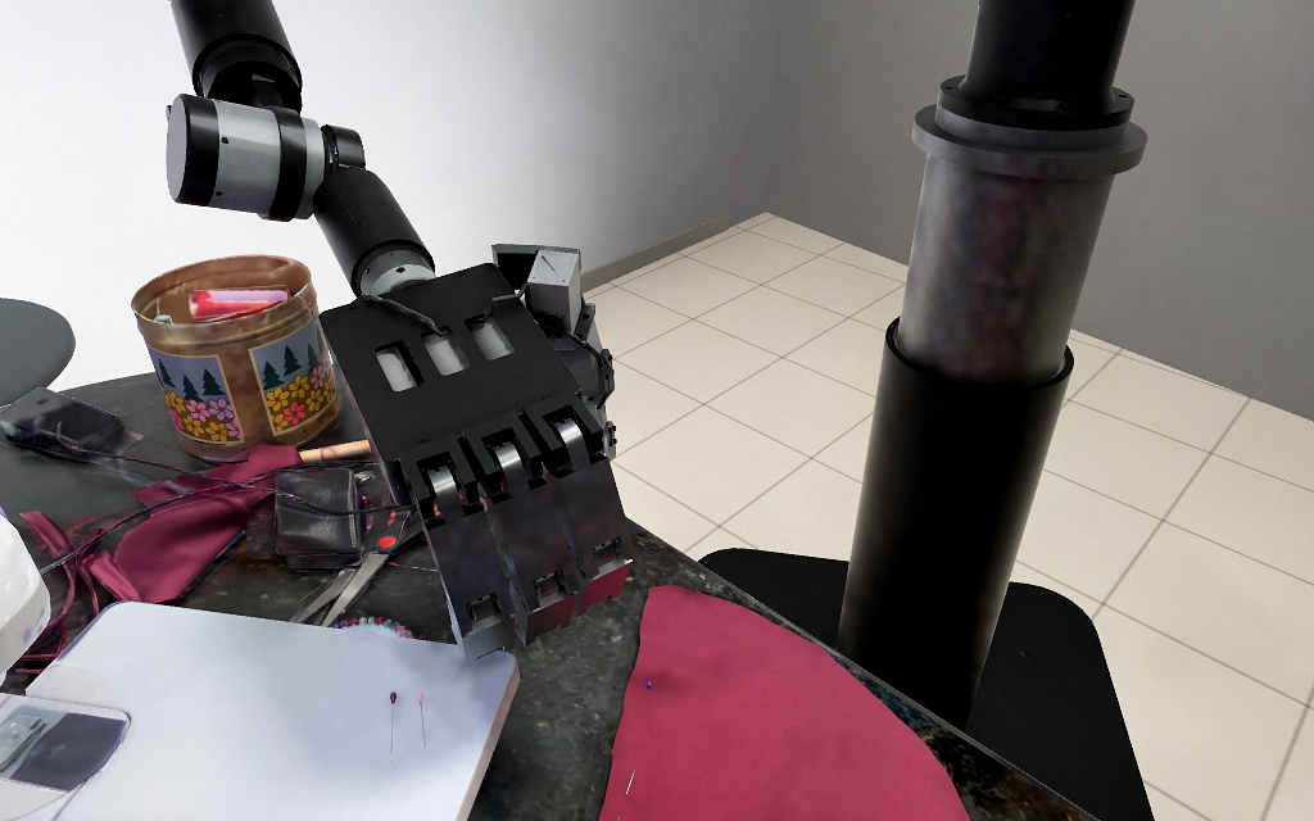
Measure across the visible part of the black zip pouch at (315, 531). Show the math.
Real size ≈ 6.3 cm
Edge pixels: (276, 531), (358, 531)
Size in pixels = 358 − 276 = 82 px
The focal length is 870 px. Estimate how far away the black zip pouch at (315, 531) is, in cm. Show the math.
Distance = focal length × real size ÷ size in pixels = 870 × 6.3 ÷ 82 = 66.8 cm
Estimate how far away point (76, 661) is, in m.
0.51
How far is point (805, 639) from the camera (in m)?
0.60
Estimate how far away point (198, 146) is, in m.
0.51
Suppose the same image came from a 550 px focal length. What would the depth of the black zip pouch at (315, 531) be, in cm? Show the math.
Distance = focal length × real size ÷ size in pixels = 550 × 6.3 ÷ 82 = 42.3 cm
